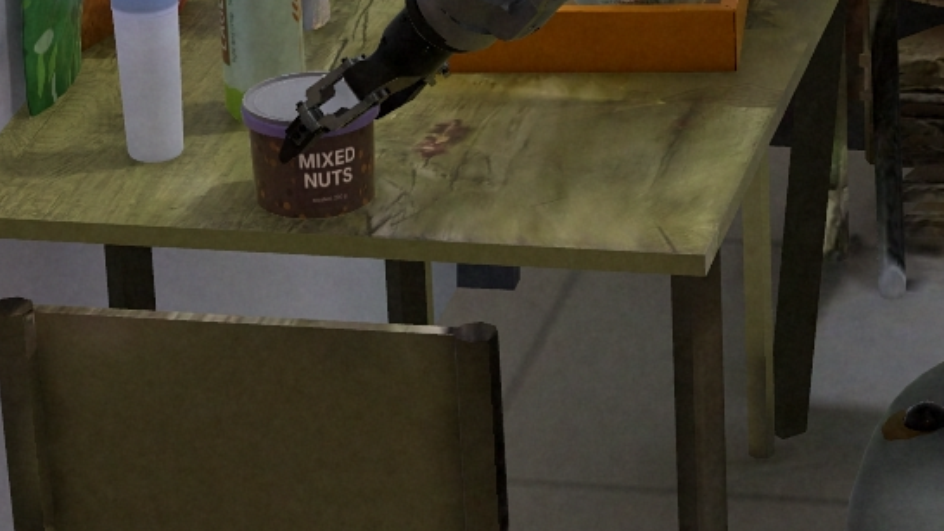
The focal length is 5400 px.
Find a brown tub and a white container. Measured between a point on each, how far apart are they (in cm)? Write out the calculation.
Brown tub: at (344, 191), depth ≈ 399.1 cm
White container: at (149, 132), depth ≈ 410.4 cm
Offset across the image ≈ 15.5 cm
Depth offset = 410.4 - 399.1 = 11.3 cm
Distance = √(offset across the image² + depth offset²) = √(15.5² + 11.3²) = 19.2 cm
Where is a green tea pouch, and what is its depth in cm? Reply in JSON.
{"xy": [47, 68], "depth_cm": 422.3}
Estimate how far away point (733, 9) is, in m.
4.190
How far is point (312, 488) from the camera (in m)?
3.601
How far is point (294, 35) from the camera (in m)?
4.146
